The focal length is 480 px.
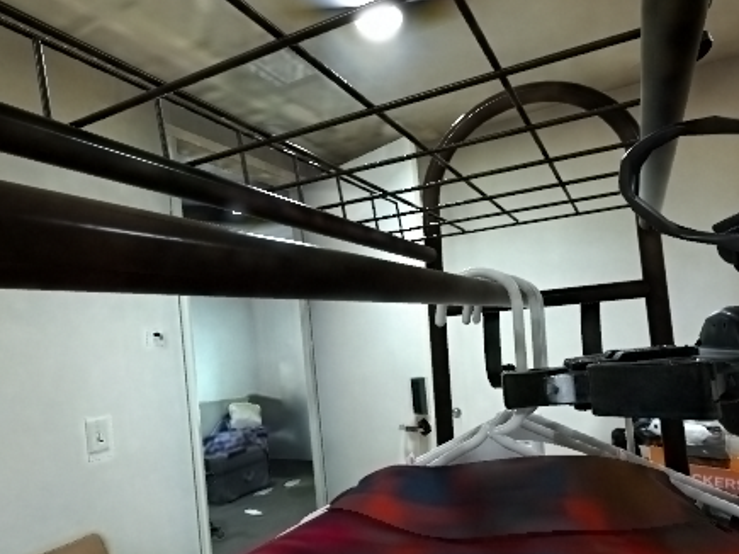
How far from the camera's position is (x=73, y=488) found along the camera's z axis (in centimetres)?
168.6

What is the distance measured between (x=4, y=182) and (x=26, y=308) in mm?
1918

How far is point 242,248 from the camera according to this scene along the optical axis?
0.12 meters

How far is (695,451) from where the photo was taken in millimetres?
1516

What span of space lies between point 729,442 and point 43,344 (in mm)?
2412

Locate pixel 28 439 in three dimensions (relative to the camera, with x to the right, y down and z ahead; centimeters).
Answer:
(-107.6, 53.3, 161.0)

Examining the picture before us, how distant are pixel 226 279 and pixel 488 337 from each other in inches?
15.87

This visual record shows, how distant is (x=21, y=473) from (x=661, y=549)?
74.66 inches

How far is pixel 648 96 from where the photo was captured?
0.17 metres

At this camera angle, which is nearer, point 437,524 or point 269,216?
point 437,524

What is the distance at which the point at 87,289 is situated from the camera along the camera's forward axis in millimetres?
91

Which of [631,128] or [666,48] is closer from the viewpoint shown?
[666,48]

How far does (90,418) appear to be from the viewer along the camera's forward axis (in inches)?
69.68

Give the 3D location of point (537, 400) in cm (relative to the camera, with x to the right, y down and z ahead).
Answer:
(9.8, 7.2, 25.8)

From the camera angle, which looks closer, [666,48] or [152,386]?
[666,48]

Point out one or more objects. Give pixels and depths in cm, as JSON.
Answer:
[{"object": "clothes rack", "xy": [68, 238], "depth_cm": 8.3}]

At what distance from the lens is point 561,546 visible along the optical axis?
0.796ft

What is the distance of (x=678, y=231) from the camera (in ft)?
0.54
